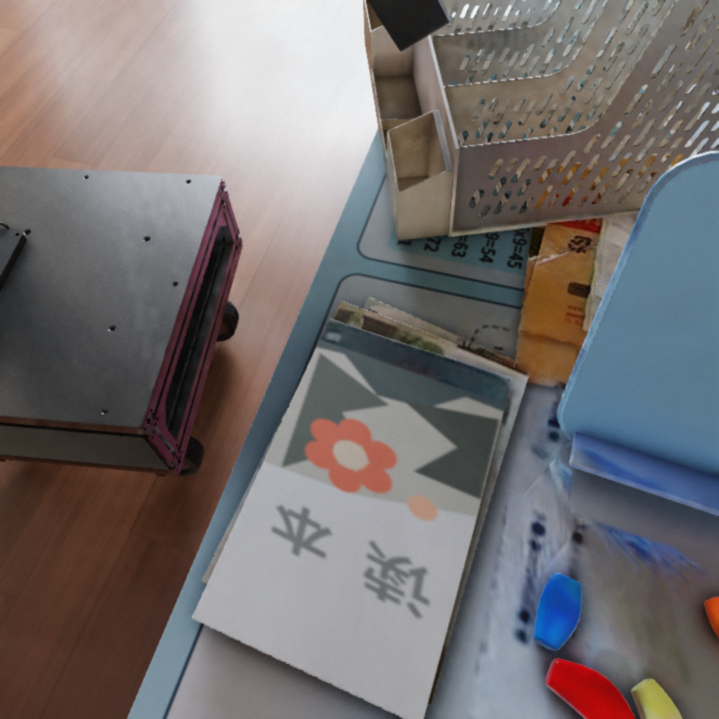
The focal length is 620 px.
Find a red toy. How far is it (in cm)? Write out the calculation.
Location: (601, 697)
Edge pixels: (576, 710), (605, 676)
Span in pixels = sqrt((605 - 576)^2 + (710 - 676)^2) = 45 px
Real span: about 2.7 cm
Depth = focal length * real span / span in pixels = 620 * 2.7 / 45 = 37.2 cm
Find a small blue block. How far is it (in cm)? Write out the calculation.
Location: (563, 603)
Edge pixels: (549, 649), (567, 576)
Span in pixels = sqrt((567 - 549)^2 + (649 - 576)^2) = 75 px
Real span: about 4.6 cm
Depth = focal length * real span / span in pixels = 620 * 4.6 / 75 = 38.0 cm
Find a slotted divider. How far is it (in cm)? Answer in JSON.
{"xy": [458, 104], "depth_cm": 55.3}
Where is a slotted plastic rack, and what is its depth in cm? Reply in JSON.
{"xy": [416, 119], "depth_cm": 56.2}
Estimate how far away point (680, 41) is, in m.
0.434
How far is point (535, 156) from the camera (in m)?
0.511
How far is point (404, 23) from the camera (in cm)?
41.4
